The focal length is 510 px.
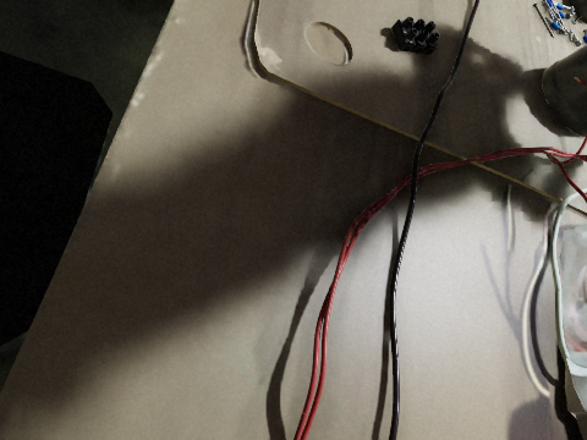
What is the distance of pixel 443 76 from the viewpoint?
1.234 ft

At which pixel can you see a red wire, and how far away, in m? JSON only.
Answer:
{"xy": [319, 322], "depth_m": 0.240}

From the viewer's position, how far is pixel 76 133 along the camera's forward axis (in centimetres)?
113.6

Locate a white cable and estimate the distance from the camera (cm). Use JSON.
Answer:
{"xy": [553, 251], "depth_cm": 34.7}

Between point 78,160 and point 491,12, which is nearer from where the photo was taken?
point 491,12

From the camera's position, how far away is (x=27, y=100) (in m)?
1.12

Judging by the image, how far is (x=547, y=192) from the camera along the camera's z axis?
1.229 feet

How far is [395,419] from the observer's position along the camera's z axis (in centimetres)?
24.1

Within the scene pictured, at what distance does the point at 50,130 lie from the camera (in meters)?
1.11

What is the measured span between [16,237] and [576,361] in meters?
1.00

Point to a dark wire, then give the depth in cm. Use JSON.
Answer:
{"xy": [396, 381], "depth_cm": 25.2}

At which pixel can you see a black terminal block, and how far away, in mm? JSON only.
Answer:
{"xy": [418, 32], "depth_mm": 366}

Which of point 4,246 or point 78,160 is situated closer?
point 4,246

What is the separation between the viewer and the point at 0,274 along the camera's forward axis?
974mm

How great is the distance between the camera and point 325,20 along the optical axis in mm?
342

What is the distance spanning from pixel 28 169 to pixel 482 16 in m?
0.95

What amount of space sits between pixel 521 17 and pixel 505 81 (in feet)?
0.32

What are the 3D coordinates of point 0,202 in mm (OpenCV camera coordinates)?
(-564, -34, 1021)

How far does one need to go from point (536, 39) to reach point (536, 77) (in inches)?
1.99

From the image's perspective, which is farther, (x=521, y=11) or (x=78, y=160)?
(x=78, y=160)

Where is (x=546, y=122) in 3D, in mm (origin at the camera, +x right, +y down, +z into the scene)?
(212, -81, 415)
